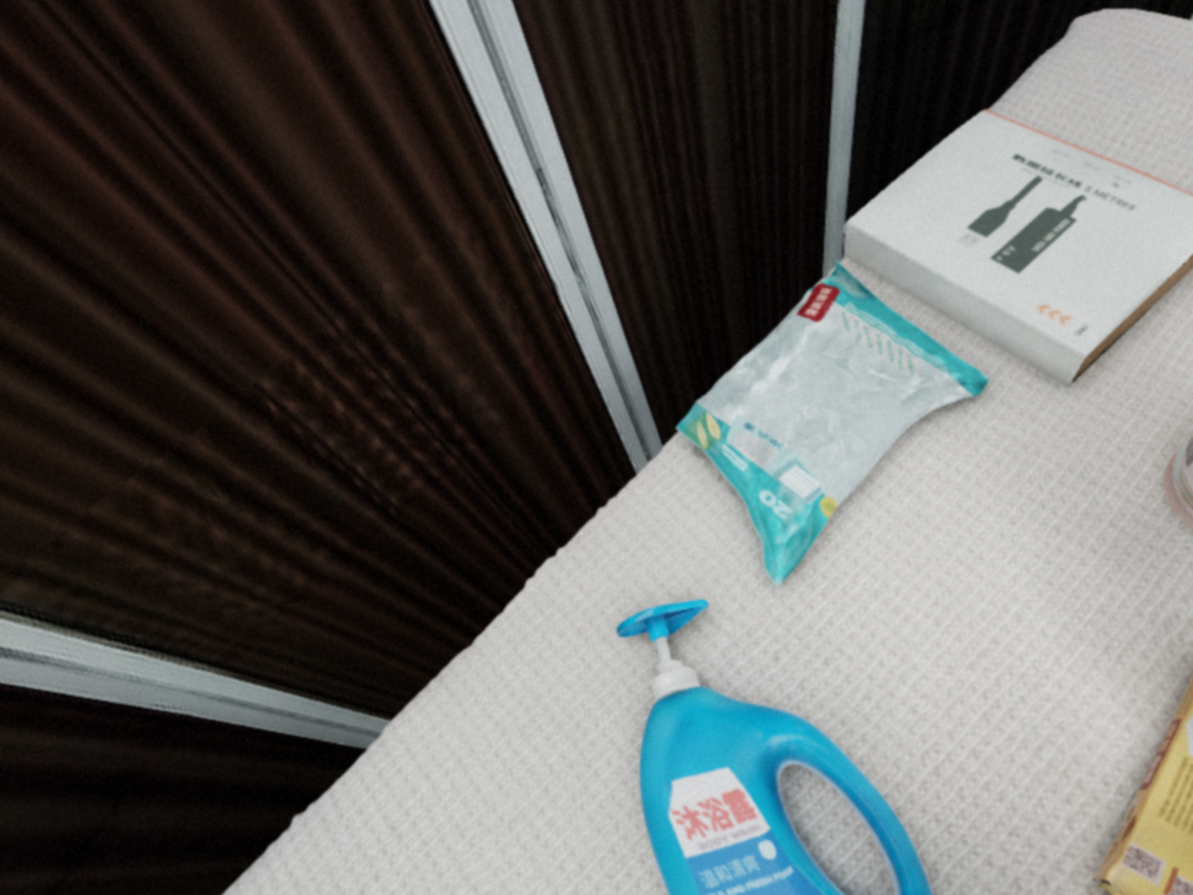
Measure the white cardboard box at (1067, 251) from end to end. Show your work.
Actual span ≈ 21.8 cm
Endpoints: (916, 162), (1156, 303)
Apparent span = √((1156 − 916)² + (303 − 162)²) = 278 px
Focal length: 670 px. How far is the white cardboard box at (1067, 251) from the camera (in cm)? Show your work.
Distance from the camera = focal length × actual span ÷ apparent span = 670 × 21.8 ÷ 278 = 52.5 cm
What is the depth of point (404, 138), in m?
0.46
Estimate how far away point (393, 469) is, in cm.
65.1
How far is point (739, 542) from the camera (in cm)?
50.5
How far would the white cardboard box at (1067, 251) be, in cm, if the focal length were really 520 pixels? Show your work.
Distance from the camera = focal length × actual span ÷ apparent span = 520 × 21.8 ÷ 278 = 40.8 cm
